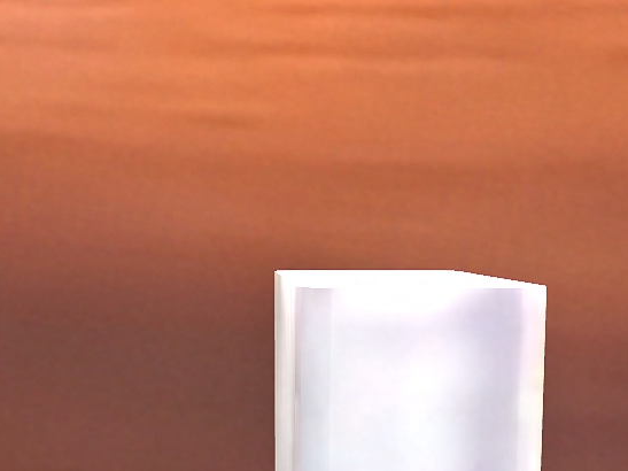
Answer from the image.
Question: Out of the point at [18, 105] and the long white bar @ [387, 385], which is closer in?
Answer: The long white bar @ [387, 385].

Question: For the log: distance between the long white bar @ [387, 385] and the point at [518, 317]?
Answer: About 0.009 meters.

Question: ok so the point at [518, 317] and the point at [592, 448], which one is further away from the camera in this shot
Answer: The point at [592, 448].

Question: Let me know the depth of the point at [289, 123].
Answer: About 0.159 meters.

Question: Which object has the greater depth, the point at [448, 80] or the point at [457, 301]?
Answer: The point at [448, 80].

